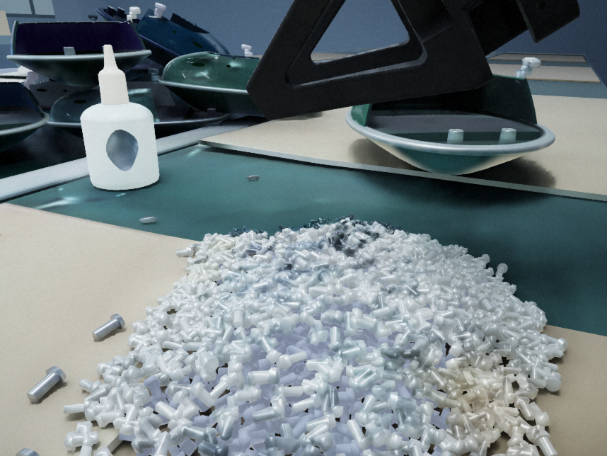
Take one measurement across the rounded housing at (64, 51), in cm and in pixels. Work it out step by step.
True size ≈ 14.2 cm
Opposite edges: (6, 58), (143, 43)
Size in the image = √((143 − 6)² + (58 − 43)²) = 138 px
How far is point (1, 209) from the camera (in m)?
0.28
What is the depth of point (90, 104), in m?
0.50
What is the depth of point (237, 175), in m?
0.37
